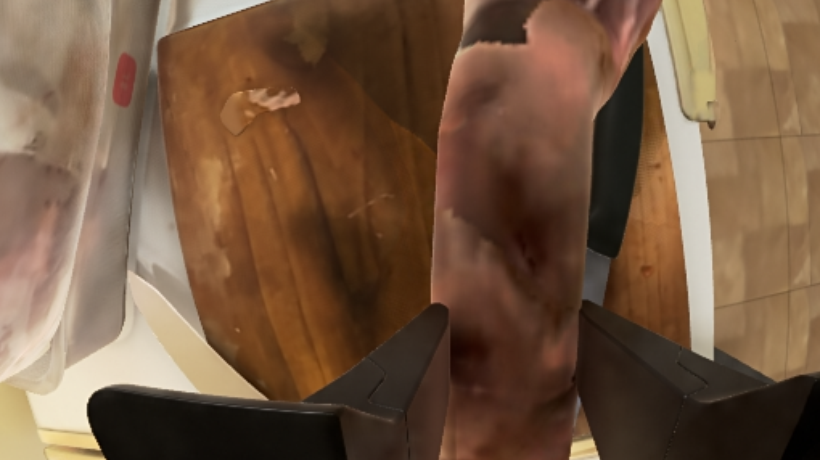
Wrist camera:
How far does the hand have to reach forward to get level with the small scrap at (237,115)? 0.165 metres.
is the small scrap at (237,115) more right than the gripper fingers No.
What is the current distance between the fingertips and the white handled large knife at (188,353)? 0.241 metres.
